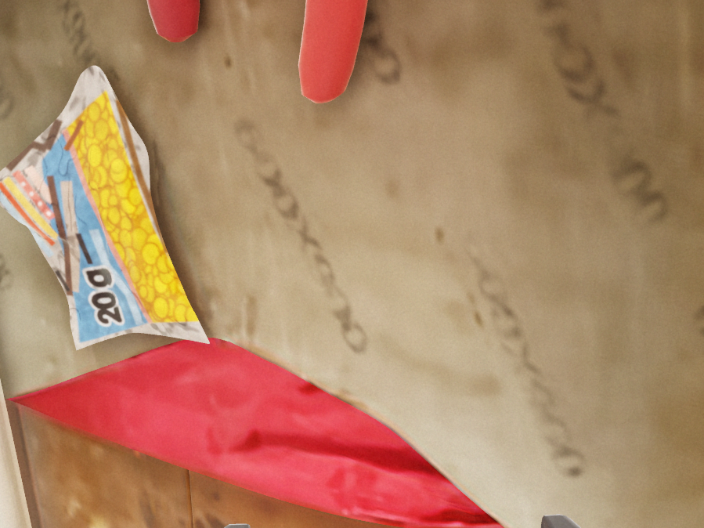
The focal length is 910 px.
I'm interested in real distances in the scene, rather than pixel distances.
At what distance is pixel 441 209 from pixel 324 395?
0.088 m

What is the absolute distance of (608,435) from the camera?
242 mm

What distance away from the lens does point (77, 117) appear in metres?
0.291

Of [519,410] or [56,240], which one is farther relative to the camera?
[56,240]

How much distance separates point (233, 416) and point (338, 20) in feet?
0.522

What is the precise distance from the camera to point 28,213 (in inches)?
11.76

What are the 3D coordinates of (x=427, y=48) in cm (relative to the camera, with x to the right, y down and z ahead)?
(1.8, -5.2, 21.9)

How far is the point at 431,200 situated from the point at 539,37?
0.166 ft

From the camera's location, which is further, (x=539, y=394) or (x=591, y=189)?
(x=539, y=394)

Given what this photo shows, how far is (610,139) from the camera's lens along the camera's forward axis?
8.11 inches

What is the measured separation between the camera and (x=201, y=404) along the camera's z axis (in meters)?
0.326

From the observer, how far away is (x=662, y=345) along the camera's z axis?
22.9 cm

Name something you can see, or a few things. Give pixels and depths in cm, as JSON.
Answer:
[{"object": "red-handled cutting pliers", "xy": [336, 24], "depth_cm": 21.0}, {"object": "snack packet", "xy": [86, 175], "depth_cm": 29.1}]

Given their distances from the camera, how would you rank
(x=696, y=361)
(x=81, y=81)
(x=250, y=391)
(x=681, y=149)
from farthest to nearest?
(x=250, y=391), (x=81, y=81), (x=696, y=361), (x=681, y=149)

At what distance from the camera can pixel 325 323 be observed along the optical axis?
0.903 ft

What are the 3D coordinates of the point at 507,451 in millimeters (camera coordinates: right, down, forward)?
(43, 53, 253)

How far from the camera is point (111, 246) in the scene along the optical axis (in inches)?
11.70

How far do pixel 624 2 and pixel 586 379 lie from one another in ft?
0.312
